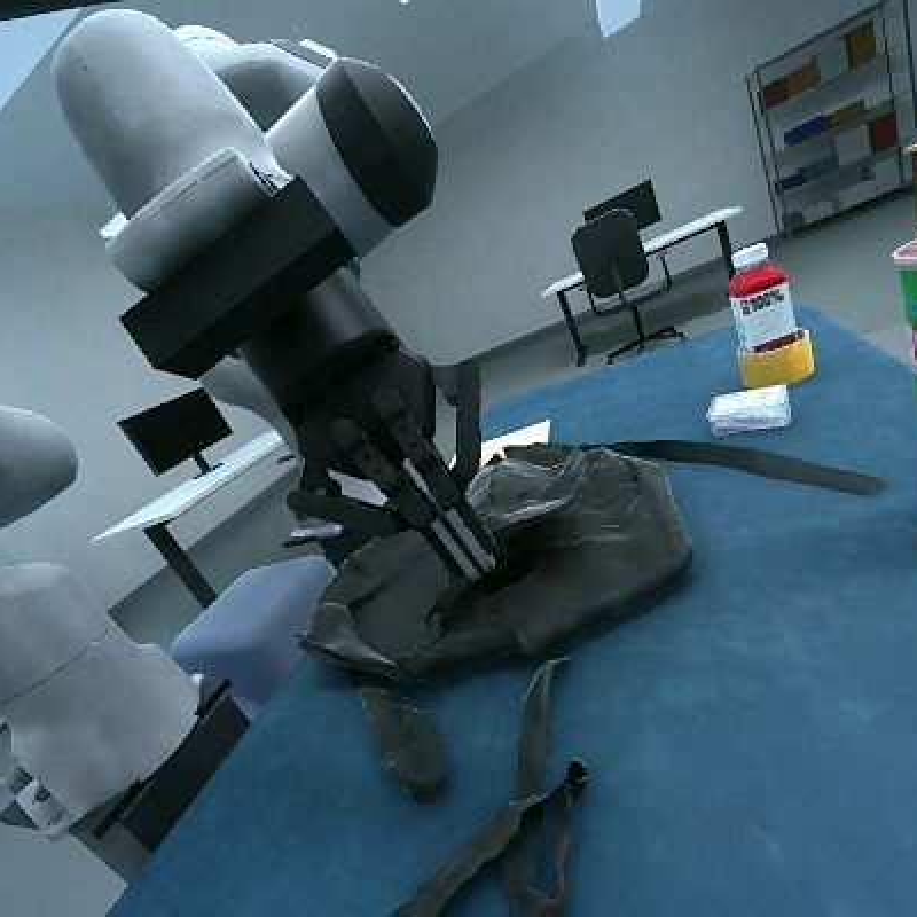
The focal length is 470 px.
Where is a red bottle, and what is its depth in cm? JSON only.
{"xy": [759, 328], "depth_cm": 64.4}
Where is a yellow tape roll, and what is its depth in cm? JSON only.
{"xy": [794, 363], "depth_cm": 64.3}
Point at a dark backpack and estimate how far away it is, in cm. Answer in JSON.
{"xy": [613, 539], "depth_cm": 45.0}
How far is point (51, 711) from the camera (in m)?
0.45
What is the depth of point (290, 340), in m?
0.22
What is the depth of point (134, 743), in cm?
48.0
